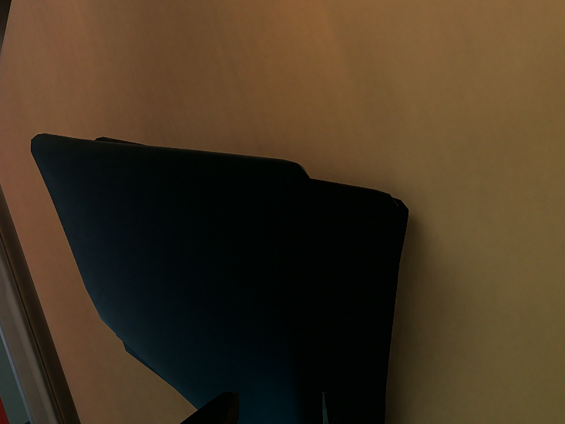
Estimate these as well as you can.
Exercise: find the lateral displacement from the fingertips to the folded towel at column 197, row 299. Measure in mm. Count left as positive.

34

Exercise: find the lateral displacement from the fingertips to the surface at column 482, row 161. Measure in mm. Positive means left.

-61

Exercise: find the lateral displacement from the fingertips to the surface at column 428, row 239. Measure in mm. Use signs: + is left.

-51

Exercise: find the lateral displacement from the fingertips to the surface at column 402, row 112. Measure in mm. Positive means left.

-41

find the forward offset of the surface at column 402, row 112 from the fingertips along the gripper's axis
Measure in mm.

25

